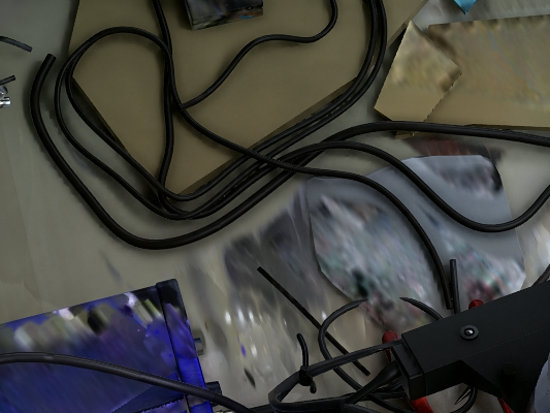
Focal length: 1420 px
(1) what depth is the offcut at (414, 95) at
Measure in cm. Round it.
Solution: 113 cm
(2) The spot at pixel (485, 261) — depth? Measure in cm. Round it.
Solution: 107 cm
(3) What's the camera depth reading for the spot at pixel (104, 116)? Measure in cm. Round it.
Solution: 112 cm
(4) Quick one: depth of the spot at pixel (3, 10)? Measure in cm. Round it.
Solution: 118 cm
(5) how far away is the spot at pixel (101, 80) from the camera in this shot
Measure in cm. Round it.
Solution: 114 cm
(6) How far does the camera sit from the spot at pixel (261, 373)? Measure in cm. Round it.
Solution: 103 cm
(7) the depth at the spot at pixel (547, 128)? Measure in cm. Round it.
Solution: 113 cm
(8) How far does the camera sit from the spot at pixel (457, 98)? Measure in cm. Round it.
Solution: 114 cm
